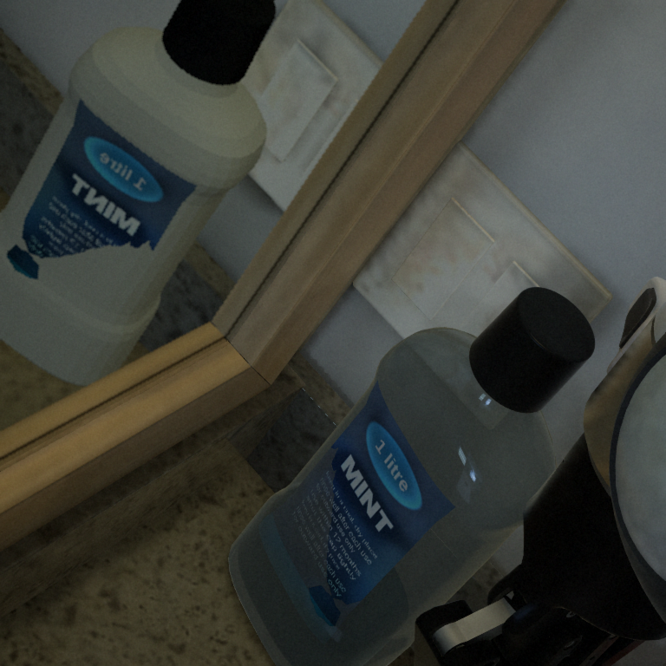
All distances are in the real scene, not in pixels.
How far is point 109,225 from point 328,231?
187 mm

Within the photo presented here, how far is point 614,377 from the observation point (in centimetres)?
49.0

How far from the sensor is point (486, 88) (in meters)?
0.63

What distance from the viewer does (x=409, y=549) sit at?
689 millimetres

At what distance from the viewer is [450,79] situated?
0.58 m

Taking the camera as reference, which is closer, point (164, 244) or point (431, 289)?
point (164, 244)

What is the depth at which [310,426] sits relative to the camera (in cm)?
81.3

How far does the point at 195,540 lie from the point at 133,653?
0.09m

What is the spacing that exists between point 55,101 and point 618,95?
1.134ft

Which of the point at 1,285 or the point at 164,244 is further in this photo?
the point at 164,244

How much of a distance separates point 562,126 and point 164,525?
1.055 ft

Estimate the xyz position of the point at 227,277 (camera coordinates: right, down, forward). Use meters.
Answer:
(-0.047, -0.025, 0.621)

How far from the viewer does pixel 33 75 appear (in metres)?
0.36

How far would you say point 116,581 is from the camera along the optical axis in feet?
2.49

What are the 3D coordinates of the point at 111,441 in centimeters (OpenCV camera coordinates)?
(-10.2, 5.0, 63.8)

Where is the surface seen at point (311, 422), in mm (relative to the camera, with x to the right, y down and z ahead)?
(-12, 52, 812)

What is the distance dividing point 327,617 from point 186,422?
132mm

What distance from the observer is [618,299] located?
0.69 m

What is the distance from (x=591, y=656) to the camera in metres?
0.56

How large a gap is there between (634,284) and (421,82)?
0.547 feet

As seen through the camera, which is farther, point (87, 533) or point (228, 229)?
point (87, 533)

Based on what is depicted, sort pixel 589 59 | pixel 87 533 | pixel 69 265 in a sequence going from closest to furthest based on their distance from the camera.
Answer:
pixel 69 265, pixel 589 59, pixel 87 533

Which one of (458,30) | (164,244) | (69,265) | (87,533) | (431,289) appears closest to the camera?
(69,265)
